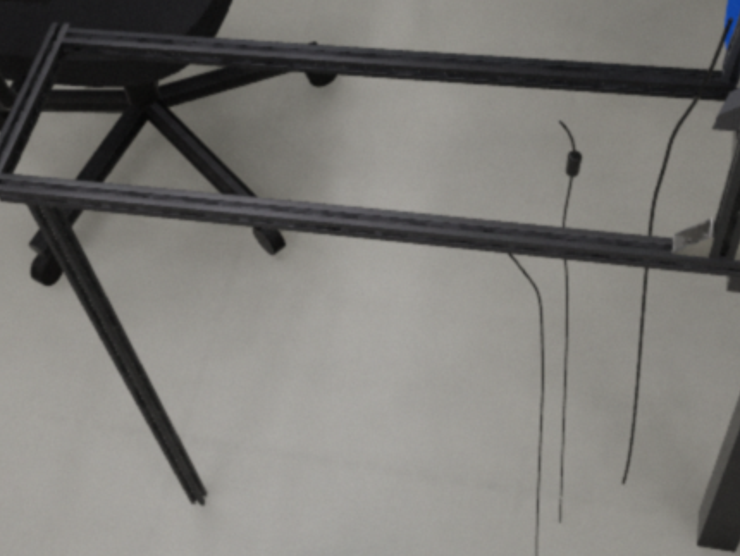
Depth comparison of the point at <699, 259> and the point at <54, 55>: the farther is the point at <54, 55>.
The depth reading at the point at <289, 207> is 1041 mm.
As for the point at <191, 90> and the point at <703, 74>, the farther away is the point at <191, 90>.
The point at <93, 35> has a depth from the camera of 1180 mm.
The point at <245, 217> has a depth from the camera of 1045 mm.
